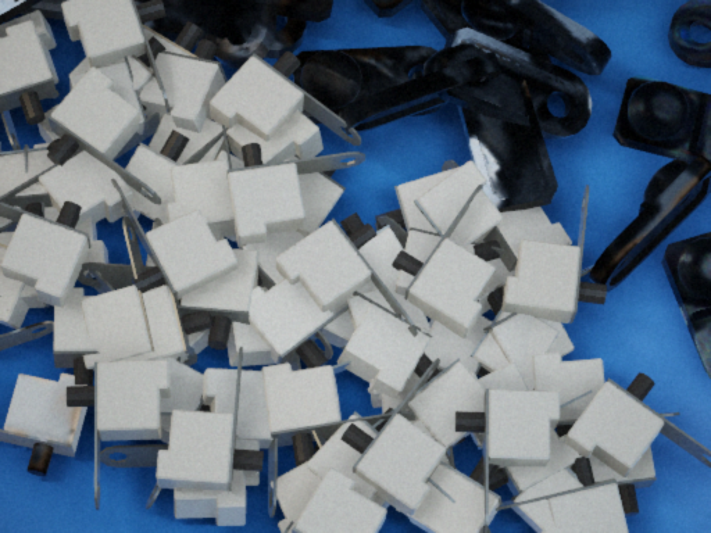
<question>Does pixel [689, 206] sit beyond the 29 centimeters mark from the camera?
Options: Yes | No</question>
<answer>Yes</answer>
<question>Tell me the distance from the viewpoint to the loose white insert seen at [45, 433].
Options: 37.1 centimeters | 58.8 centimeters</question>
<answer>58.8 centimeters</answer>
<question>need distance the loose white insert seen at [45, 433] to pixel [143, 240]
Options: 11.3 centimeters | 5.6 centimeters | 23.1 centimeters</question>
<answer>5.6 centimeters</answer>
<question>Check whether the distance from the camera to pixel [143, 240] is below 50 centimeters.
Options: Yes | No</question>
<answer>No</answer>
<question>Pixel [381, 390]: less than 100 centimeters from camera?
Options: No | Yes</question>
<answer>Yes</answer>
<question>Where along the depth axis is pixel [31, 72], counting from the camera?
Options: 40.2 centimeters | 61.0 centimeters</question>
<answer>61.0 centimeters</answer>
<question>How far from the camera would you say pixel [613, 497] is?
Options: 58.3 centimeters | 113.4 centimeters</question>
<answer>58.3 centimeters</answer>
